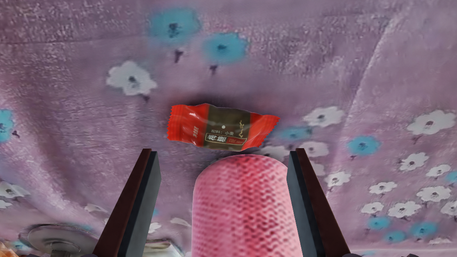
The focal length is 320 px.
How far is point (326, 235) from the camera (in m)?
0.116
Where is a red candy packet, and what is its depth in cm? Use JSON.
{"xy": [200, 126], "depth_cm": 18.4}
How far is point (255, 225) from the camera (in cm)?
18.8
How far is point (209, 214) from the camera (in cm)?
20.2
